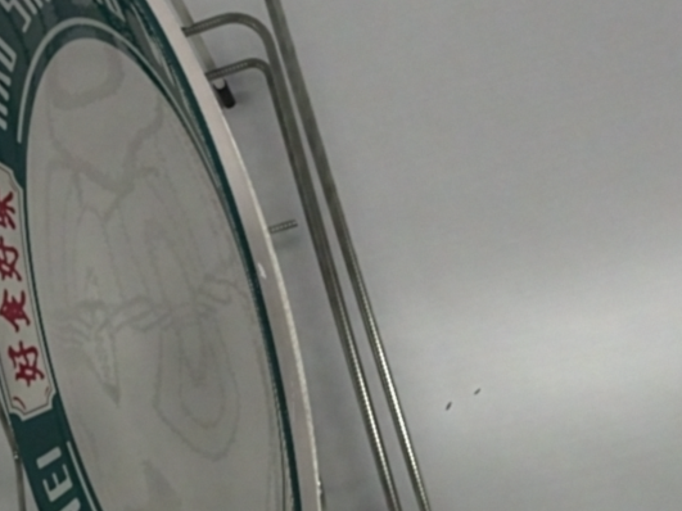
**Estimate the distance between the camera and the green rimmed plate near [122, 227]. Give it in millimeters.**
184 mm

**Estimate the distance between the camera and the spot at pixel [188, 380]. Give it in millimeters.**
171 mm

**Estimate the distance between the camera and the spot at pixel [148, 328]. Give it in millimeters.**
183 mm

**Estimate the distance between the camera and the spot at pixel [326, 379]. Give it in millimeters.**
326 mm

**Estimate the distance between the camera and the spot at pixel [396, 274]. Give it in millimeters.**
330 mm

**Estimate the distance between the camera and the spot at pixel [152, 44]. Give it in millimeters.**
135 mm

